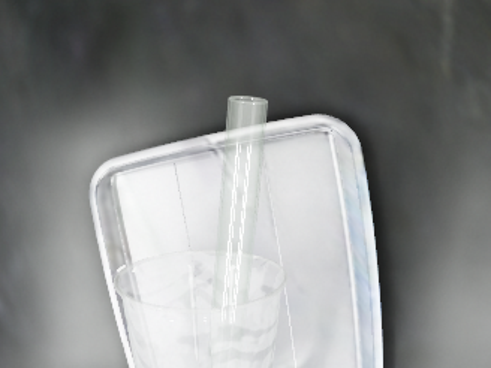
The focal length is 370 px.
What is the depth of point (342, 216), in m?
0.187
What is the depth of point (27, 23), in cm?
20.9
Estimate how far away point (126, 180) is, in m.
0.210
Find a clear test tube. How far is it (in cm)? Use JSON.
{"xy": [228, 264], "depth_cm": 17.7}
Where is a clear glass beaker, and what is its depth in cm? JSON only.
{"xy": [196, 359], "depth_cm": 13.9}
